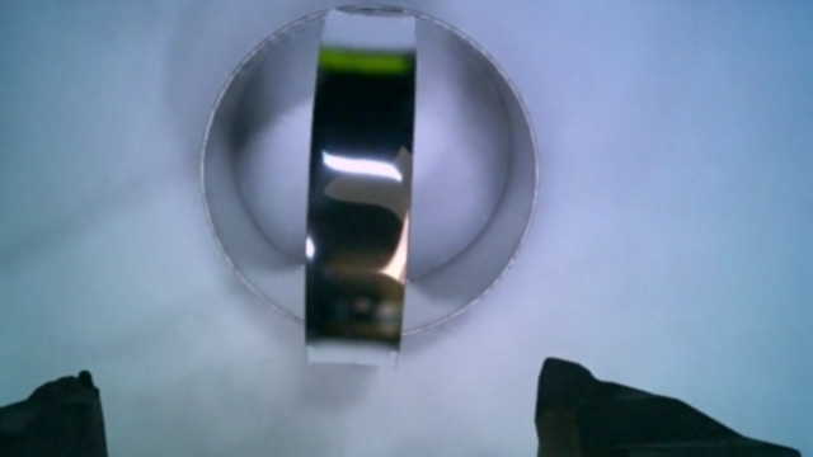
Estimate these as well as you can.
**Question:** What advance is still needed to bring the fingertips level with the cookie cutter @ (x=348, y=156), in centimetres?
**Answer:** Only counting the approach direction, the cookie cutter @ (x=348, y=156) is forward of the fingertip plane by 3.9 cm.

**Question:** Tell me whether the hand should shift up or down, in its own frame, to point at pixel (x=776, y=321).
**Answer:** To aim directly at pixel (x=776, y=321), the end effector must shift, in its own frame, down.

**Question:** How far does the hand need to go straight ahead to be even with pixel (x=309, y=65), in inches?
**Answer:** The axial distance from the jaws to pixel (x=309, y=65) is 4.5 in.

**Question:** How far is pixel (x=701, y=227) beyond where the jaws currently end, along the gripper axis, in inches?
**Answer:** The approach-axis offset between the TCP and pixel (x=701, y=227) is 4.3 in.

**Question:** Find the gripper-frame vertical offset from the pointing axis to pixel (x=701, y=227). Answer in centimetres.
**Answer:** The gripper's vertical error to pixel (x=701, y=227), expressed in its own frame, is 3.0 cm down.

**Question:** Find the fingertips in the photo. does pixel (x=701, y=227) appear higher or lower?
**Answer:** In the photo, pixel (x=701, y=227) appears higher than the fingertips.

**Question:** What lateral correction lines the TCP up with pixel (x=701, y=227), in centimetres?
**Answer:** Compared with the fingertips, pixel (x=701, y=227) sits off to the side by 7.8 cm right.

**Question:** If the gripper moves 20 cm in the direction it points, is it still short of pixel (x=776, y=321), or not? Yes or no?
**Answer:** No

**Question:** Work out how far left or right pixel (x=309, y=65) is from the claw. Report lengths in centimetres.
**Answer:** For the fingers to line up with pixel (x=309, y=65), the hand should shift 1.2 cm left.

